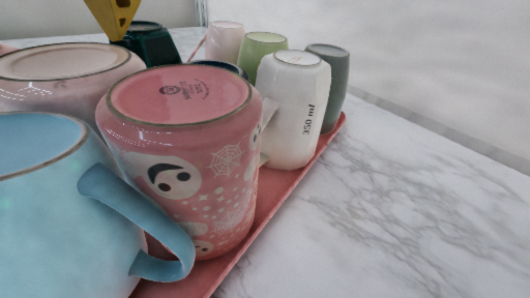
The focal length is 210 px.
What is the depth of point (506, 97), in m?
0.286
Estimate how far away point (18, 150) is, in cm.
8.4
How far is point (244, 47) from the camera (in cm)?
26.3
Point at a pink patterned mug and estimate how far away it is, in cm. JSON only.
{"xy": [176, 115], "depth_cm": 9.6}
